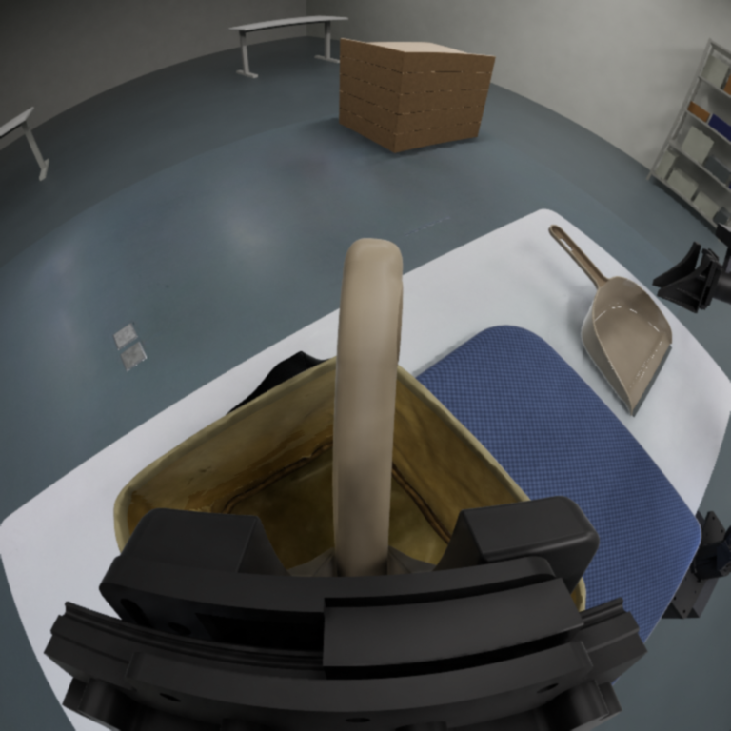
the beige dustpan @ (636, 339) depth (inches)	20.1
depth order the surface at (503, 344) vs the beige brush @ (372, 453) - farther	surface at (503, 344)
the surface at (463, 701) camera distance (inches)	0.9
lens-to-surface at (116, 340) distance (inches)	51.5
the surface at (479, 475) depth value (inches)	9.2
